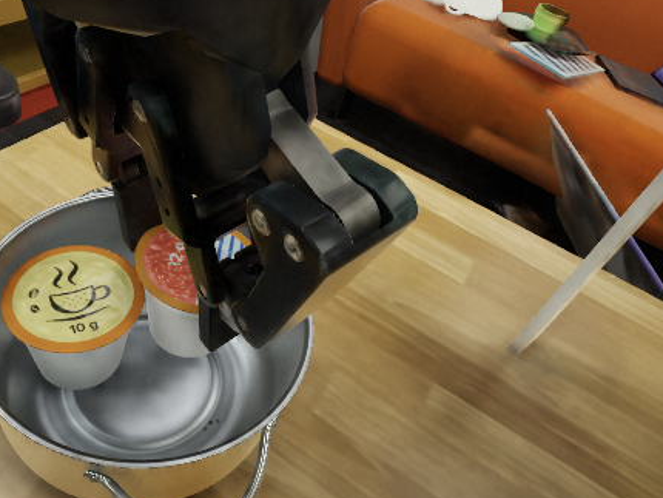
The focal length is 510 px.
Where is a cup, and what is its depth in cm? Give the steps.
Location: (102, 295)
Edge pixels: (38, 254), (119, 363)
Size in pixels = sqrt((119 - 38)^2 + (363 - 254)^2) = 136 px
True size ≈ 5.5 cm
Depth = focal length * true size / size in pixels = 510 * 5.5 / 136 = 20.6 cm
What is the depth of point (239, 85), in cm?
9.4
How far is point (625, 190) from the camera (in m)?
1.442
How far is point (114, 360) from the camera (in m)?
0.207
